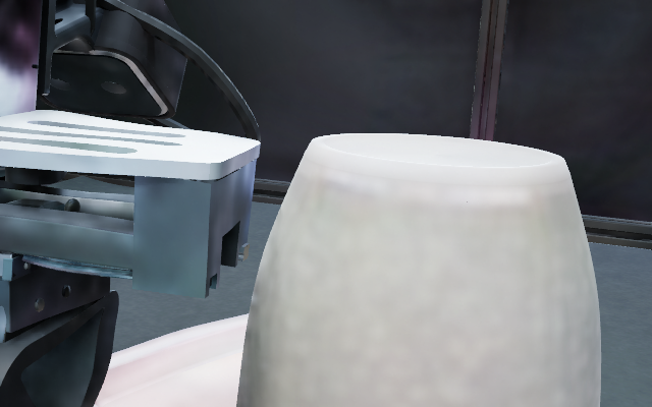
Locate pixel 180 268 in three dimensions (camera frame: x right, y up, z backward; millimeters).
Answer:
(-27, -12, -142)

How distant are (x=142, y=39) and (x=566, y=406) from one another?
16.1 centimetres

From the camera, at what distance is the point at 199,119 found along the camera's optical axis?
749 mm

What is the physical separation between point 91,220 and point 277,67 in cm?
57.7

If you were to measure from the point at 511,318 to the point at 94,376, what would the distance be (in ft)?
0.353

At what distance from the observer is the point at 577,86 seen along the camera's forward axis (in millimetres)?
645

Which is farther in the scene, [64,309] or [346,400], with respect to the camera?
[346,400]

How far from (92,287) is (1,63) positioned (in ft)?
0.185

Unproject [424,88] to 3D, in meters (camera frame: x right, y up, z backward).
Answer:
(0.091, 0.107, -0.693)

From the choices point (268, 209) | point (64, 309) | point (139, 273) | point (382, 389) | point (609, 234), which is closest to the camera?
point (139, 273)

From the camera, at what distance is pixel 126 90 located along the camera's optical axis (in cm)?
23.8

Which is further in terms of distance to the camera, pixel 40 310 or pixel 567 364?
pixel 567 364

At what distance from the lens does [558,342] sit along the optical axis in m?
0.206

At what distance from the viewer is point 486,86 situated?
62.7 centimetres

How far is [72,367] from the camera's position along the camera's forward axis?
18.3cm

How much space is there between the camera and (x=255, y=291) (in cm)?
24.1

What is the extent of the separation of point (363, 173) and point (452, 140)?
77 millimetres

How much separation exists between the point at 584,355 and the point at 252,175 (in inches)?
4.45

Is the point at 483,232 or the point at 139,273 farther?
the point at 483,232

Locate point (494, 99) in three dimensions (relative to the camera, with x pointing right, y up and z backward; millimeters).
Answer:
(140, 86, -621)

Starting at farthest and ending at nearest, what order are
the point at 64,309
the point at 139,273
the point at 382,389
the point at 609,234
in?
1. the point at 609,234
2. the point at 382,389
3. the point at 64,309
4. the point at 139,273

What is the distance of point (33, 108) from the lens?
192mm

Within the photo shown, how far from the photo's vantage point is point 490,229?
20.0 centimetres
